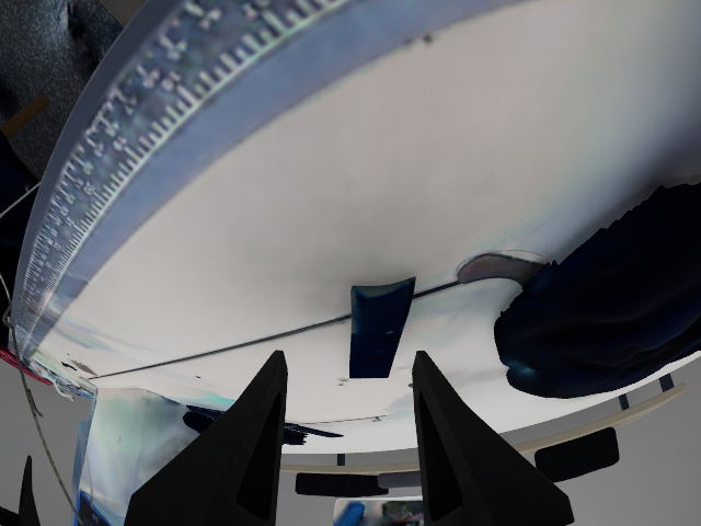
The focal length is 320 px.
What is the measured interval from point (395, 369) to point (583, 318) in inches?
4.27

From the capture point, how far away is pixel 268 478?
88mm

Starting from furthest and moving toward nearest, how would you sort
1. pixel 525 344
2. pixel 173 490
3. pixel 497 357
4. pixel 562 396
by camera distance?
pixel 562 396, pixel 497 357, pixel 525 344, pixel 173 490

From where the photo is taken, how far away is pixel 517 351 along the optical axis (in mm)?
155

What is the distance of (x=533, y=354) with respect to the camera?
15.9cm

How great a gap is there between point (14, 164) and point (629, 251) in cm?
102.5

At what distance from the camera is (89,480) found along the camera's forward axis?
223 mm

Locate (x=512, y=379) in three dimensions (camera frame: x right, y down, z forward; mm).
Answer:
(114, 83, 194)

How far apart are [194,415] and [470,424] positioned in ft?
1.108

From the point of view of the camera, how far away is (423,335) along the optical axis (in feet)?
0.474

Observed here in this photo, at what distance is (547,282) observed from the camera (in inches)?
3.86

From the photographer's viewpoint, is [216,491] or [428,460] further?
[428,460]

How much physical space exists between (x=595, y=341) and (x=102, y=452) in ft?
1.547

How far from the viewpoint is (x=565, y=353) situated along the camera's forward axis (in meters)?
0.152

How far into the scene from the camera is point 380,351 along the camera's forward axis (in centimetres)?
14.8

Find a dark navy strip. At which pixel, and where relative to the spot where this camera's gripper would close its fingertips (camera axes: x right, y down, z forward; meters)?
[369, 324], offset (0.008, -0.012, 0.012)

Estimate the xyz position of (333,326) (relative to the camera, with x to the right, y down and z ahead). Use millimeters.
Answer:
(-7, 28, 137)

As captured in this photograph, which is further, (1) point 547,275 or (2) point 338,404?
(2) point 338,404
